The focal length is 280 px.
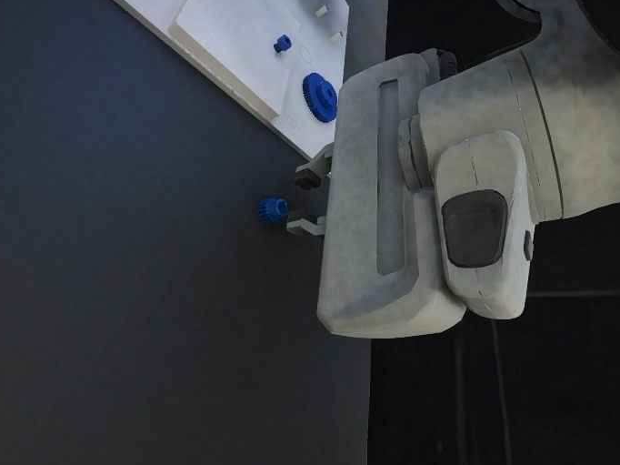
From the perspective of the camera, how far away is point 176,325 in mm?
187

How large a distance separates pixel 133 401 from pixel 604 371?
0.788 metres

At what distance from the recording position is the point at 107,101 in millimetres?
167

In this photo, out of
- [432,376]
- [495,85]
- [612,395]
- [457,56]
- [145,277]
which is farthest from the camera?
[457,56]

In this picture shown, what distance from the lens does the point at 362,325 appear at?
0.456 ft

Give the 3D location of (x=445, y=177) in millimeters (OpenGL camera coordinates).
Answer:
(62, 26, -117)

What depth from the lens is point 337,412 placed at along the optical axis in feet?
0.968

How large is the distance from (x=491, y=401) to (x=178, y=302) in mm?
723

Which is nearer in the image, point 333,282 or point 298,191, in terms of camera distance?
point 333,282

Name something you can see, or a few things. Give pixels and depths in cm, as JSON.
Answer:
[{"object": "large blue gear", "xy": [319, 91], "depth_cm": 31.6}]

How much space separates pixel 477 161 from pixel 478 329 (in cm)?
73.3

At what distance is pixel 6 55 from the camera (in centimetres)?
13.6

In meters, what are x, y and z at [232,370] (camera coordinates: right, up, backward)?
(-0.052, -0.094, -0.213)

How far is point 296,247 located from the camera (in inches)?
11.08

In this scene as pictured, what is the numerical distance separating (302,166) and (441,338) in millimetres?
692

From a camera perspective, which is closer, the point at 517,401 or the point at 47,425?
the point at 47,425

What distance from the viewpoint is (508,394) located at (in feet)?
2.017

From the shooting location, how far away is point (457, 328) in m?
0.722
